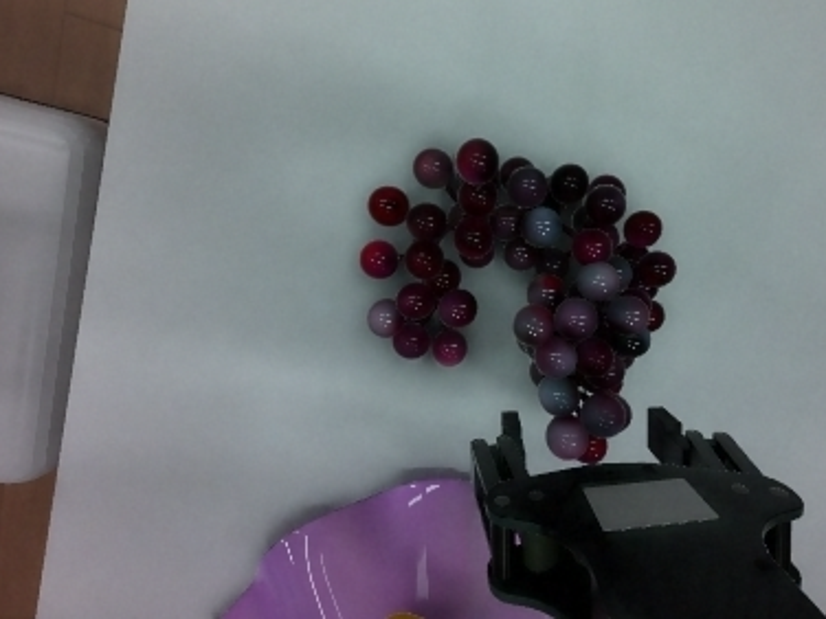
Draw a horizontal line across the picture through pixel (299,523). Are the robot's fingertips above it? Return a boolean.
true
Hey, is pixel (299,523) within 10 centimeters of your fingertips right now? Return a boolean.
false
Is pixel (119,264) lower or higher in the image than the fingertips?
higher
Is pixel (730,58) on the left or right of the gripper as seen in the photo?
right
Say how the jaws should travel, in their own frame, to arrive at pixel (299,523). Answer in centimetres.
left by 14.0 centimeters; down by 6.2 centimeters; forward by 2.7 centimeters
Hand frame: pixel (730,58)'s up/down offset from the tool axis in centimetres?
up by 18.6 centimeters
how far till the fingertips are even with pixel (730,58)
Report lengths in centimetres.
approx. 5.8 centimeters
